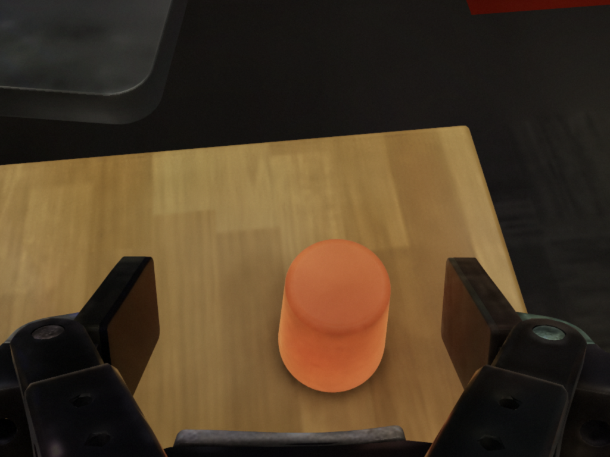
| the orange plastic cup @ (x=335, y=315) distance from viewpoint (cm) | 18.3 |
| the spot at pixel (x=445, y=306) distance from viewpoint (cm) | 14.5 |
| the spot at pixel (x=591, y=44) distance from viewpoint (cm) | 135.6 |
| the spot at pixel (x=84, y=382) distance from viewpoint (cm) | 7.9 |
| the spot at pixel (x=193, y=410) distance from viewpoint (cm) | 22.1 |
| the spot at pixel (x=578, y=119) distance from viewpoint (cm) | 124.7 |
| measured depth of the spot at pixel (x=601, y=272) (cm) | 107.1 |
